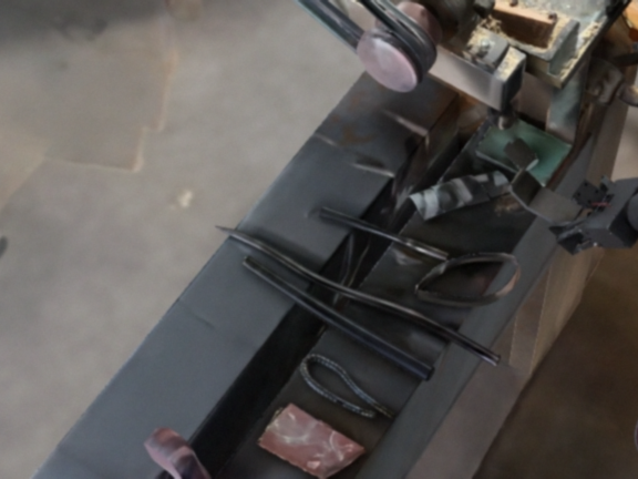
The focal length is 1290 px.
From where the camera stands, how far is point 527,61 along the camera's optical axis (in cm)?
169.3

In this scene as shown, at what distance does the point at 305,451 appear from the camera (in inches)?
67.39

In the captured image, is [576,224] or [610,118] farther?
[610,118]

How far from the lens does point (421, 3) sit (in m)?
1.645

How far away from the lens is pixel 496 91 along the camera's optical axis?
168.5cm

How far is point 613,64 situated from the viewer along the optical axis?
1918 millimetres

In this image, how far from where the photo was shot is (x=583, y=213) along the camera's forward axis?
7.420ft

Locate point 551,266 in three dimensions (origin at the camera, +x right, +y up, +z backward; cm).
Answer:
(40.4, -4.7, -224.5)

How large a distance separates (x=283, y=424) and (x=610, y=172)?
2.895 feet

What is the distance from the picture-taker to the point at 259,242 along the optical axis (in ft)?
6.183

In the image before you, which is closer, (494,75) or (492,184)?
(494,75)

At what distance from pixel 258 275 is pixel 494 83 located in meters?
0.443

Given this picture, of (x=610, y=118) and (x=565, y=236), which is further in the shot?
(x=610, y=118)

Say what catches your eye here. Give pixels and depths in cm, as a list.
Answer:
- reddish rectangular slab [307,454]: 170.9 cm
- long bent rod [238,234]: 189.3 cm
- dark straight rod [417,368]: 176.0 cm
- silvery grey roll [489,182]: 188.8 cm

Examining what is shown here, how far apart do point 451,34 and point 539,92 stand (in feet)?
0.894

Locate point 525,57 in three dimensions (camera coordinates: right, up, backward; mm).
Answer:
(269, 237, -1680)

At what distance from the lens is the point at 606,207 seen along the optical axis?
160.1cm

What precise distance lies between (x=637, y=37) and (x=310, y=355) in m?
0.683
